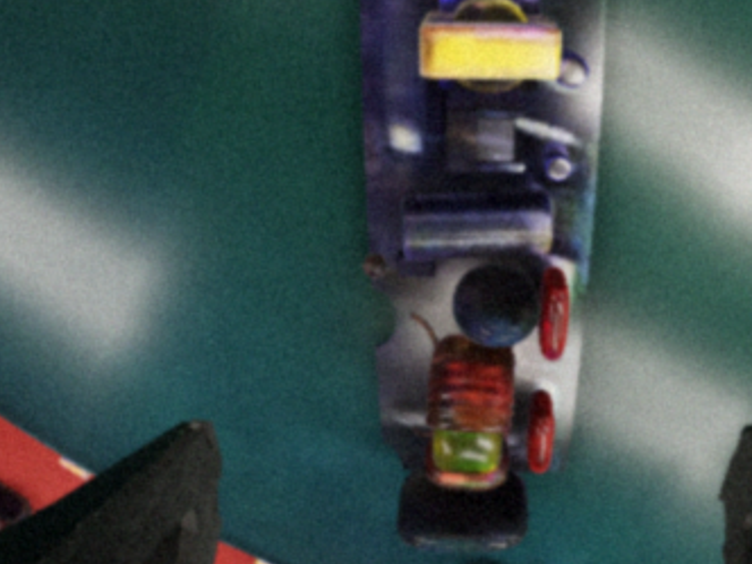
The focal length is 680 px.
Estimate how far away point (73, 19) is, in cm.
17.2
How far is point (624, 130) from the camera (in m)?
0.180
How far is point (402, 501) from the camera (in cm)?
19.7
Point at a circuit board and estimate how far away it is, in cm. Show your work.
Pixel: (440, 159)
Opposite edges: (369, 237), (591, 237)
Size in the image = 591 - 369 = 222 px
Physical size ≈ 6.1 cm
Depth = focal length * physical size / size in the image = 680 * 6.1 / 222 = 18.7 cm
